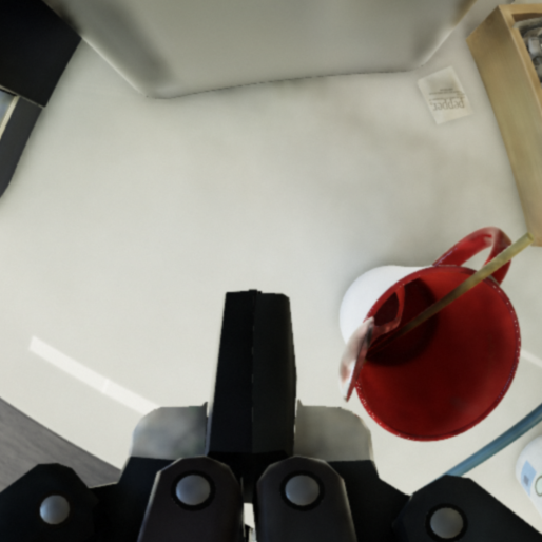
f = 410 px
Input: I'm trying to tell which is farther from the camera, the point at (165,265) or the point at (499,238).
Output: The point at (165,265) lies farther out.
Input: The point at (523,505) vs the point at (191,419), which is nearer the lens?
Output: Should be the point at (191,419).
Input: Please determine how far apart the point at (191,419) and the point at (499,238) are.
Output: They're about 201 mm apart.
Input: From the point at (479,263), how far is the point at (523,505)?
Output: Approximately 251 mm.
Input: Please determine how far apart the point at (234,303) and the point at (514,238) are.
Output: Looks like 289 mm.
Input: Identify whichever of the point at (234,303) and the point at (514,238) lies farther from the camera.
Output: The point at (514,238) is further.
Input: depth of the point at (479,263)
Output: Estimated at 289 mm.
